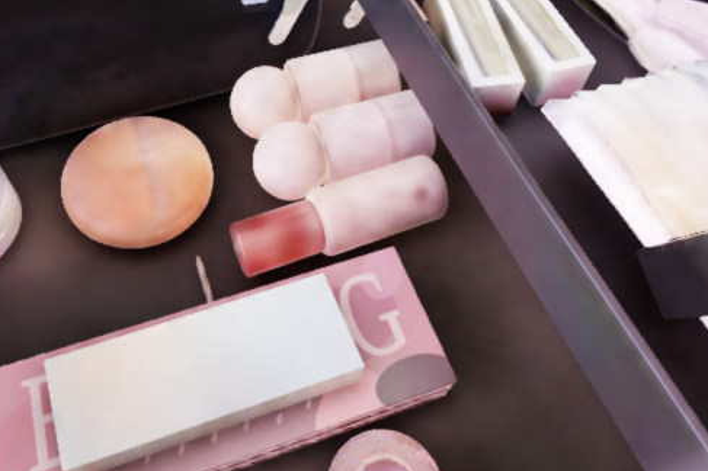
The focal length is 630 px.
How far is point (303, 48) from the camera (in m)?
0.37
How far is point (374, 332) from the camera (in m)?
0.27
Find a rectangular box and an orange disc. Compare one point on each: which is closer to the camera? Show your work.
Rectangular box: pixel (130, 420), depth ≈ 23.0 cm
Orange disc: pixel (162, 169), depth ≈ 32.5 cm
Depths: 23.0 < 32.5
Closer: rectangular box
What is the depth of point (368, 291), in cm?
27.9
